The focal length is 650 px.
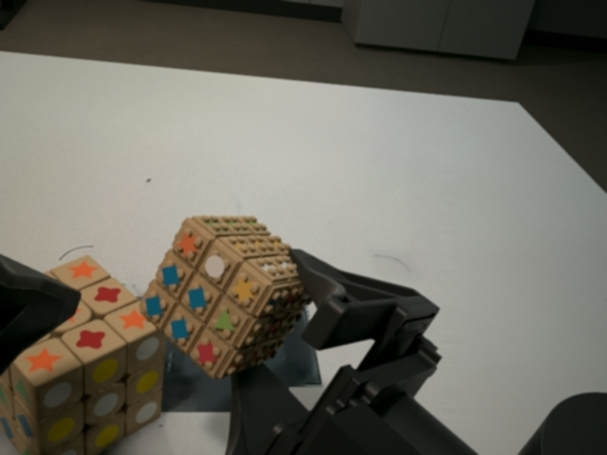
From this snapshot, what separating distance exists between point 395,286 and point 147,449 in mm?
219

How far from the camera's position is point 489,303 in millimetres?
632

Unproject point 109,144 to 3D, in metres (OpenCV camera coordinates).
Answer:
(-0.235, -0.101, 0.787)

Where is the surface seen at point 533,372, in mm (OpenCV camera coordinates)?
(197, 125, 559)

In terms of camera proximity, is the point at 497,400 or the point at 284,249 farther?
the point at 497,400

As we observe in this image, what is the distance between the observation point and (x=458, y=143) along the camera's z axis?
3.099ft

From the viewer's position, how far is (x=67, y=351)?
1.255 ft

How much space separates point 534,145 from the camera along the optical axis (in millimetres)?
980

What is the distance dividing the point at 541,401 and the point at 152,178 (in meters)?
0.463

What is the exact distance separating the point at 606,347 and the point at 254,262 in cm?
42.7

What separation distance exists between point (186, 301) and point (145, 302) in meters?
0.028

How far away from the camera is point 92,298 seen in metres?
0.424

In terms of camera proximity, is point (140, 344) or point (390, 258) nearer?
point (140, 344)

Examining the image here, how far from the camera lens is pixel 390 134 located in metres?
0.935

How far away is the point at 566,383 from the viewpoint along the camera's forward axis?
55.4 centimetres

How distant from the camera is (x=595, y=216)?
0.816 meters

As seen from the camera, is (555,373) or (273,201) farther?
(273,201)

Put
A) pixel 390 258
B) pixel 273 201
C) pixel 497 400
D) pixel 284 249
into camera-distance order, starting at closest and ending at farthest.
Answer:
pixel 284 249, pixel 497 400, pixel 390 258, pixel 273 201

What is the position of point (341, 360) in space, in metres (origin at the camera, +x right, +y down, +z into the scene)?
(0.032, 0.110, 0.537)

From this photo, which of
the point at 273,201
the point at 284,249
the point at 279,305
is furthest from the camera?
the point at 273,201

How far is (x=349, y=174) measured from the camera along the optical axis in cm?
81.3

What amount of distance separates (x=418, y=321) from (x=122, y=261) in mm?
368

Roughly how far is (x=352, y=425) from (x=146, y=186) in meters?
0.567
